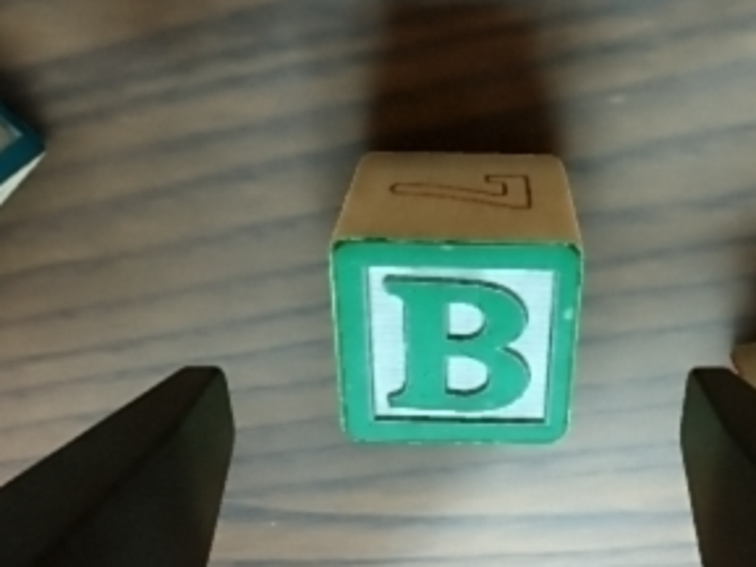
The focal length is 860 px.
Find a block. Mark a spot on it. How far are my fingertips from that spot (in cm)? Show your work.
Where the fingertips would meet: pixel (456, 406), depth ≈ 9.7 cm
Block: pixel (435, 320), depth ≈ 10.3 cm
Ahead = object depth - fingertip depth = 10.3 - 9.7 = 0.6 cm
Right of the fingertips ≈ -0.3 cm
Down from the fingertips ≈ -0.9 cm
Total distance = √(ahead² + right² + down²) = √(0.6² + (-0.3)² + (-0.9)²) = 1.1 cm
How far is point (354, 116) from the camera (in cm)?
12.2
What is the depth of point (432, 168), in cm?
11.8
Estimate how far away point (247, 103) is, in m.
0.122
